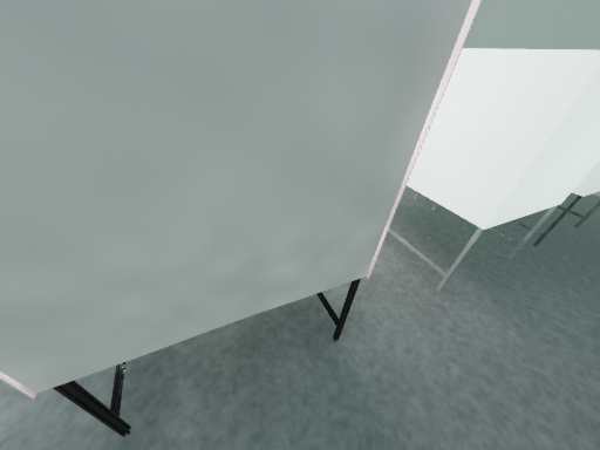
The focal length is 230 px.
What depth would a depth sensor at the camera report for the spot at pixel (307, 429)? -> 116.9 centimeters from the camera.
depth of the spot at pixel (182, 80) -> The camera is 41.9 centimeters from the spot at pixel (182, 80).
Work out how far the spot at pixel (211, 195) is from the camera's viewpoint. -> Somewhere near 56.0 centimeters.
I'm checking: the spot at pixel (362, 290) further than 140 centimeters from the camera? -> yes
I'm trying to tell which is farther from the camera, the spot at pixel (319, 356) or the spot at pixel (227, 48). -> My answer is the spot at pixel (319, 356).
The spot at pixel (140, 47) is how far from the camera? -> Close to 37.4 centimeters.
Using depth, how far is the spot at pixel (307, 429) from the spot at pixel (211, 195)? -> It comes to 130.6 centimeters.
